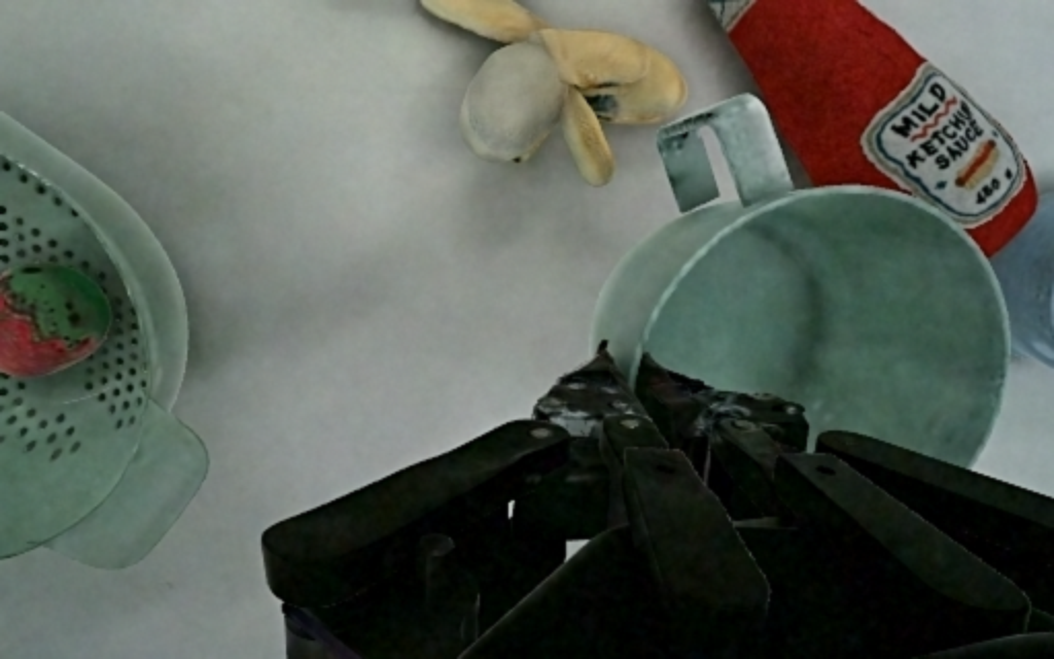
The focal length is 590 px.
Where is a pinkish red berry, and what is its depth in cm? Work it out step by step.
Pixel: (77, 318)
Edges: (55, 263), (55, 372)
Size in the image = 372 − 263 = 109 px
Physical size ≈ 5.3 cm
Depth = focal length × physical size / size in the image = 590 × 5.3 / 109 = 28.7 cm
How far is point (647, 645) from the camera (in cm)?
6.2
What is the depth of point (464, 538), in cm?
9.8
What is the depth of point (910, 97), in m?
0.27
